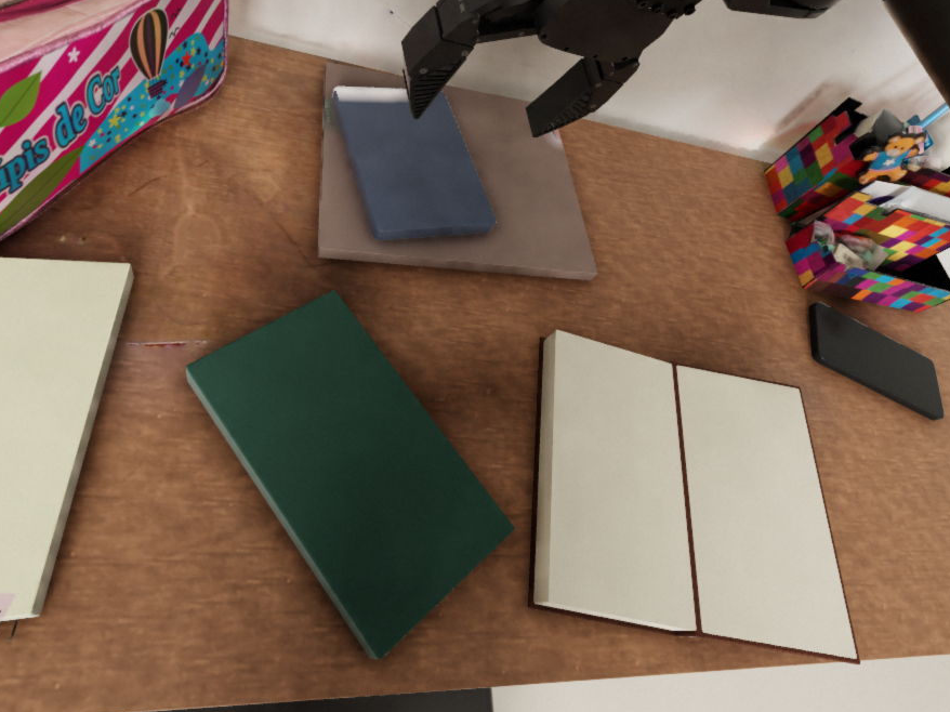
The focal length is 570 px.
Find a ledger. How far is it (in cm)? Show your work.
Location: (729, 472)
Edges: (533, 470), (828, 516)
Size in pixels = √((828 - 533)² + (516 - 470)²) = 299 px
Actual size ≈ 21.9 cm
Depth = focal length × actual size / size in pixels = 570 × 21.9 / 299 = 41.7 cm
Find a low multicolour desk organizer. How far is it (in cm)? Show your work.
Location: (947, 220)
Edges: (868, 301), (893, 181)
Size in pixels = √((893 - 868)² + (301 - 181)²) = 123 px
Actual size ≈ 12.7 cm
Depth = focal length × actual size / size in pixels = 570 × 12.7 / 123 = 58.9 cm
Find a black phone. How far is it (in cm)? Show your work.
Location: (869, 351)
Edges: (809, 327), (940, 394)
Size in pixels = √((940 - 809)² + (394 - 327)²) = 147 px
Actual size ≈ 14.8 cm
Depth = focal length × actual size / size in pixels = 570 × 14.8 / 147 = 57.4 cm
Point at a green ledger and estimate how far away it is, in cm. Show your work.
Location: (434, 515)
Edges: (264, 325), (444, 596)
Size in pixels = √((444 - 264)² + (596 - 325)²) = 325 px
Actual size ≈ 19.4 cm
Depth = focal length × actual size / size in pixels = 570 × 19.4 / 325 = 34.0 cm
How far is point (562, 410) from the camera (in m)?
0.404
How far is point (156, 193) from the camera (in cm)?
41.1
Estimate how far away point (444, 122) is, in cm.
50.1
